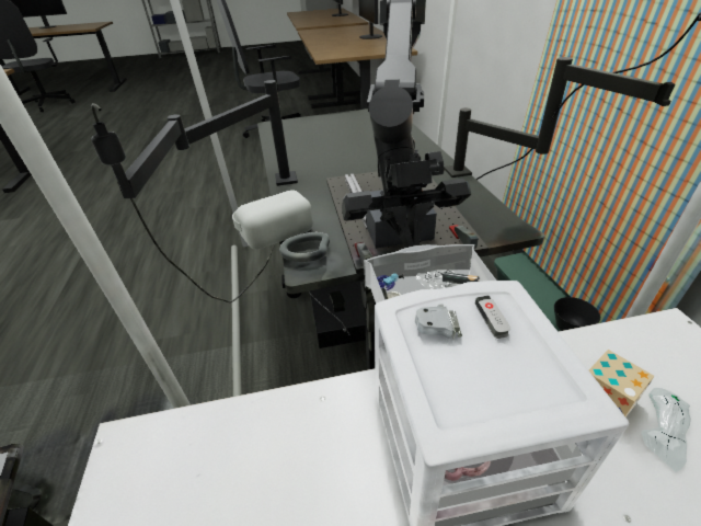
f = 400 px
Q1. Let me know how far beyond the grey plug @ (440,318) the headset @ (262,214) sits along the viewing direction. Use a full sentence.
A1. Along the viewing axis, the headset @ (262,214) lies beyond the grey plug @ (440,318) by 0.49 m.

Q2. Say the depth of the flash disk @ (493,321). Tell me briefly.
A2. The flash disk @ (493,321) is at a depth of 0.43 m.

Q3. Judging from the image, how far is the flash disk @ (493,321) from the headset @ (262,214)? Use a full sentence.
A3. The distance from the flash disk @ (493,321) to the headset @ (262,214) is 0.63 m.

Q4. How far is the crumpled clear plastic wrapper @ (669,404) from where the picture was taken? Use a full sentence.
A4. The depth of the crumpled clear plastic wrapper @ (669,404) is 0.52 m.

